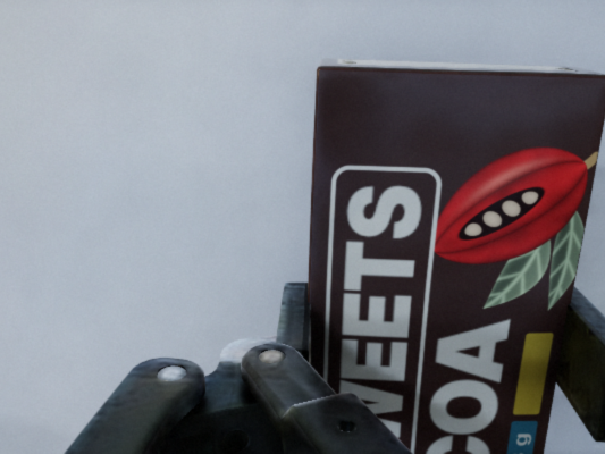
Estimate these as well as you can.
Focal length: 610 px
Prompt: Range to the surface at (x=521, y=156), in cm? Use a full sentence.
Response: In this image, the depth of the surface at (x=521, y=156) is roughly 13.3 centimetres.

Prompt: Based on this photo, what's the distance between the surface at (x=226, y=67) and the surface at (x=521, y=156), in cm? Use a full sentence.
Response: The vector from the surface at (x=226, y=67) to the surface at (x=521, y=156) has a length of 10.7 centimetres.

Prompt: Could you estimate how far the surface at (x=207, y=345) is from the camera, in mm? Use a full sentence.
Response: The camera sees the surface at (x=207, y=345) at a depth of 235 millimetres.

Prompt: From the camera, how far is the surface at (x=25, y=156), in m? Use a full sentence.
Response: From where the picture was taken, the surface at (x=25, y=156) is about 0.214 metres away.

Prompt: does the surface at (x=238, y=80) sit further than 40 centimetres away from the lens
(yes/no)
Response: no

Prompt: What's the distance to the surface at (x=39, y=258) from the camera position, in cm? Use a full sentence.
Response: The camera sees the surface at (x=39, y=258) at a depth of 22.6 centimetres.

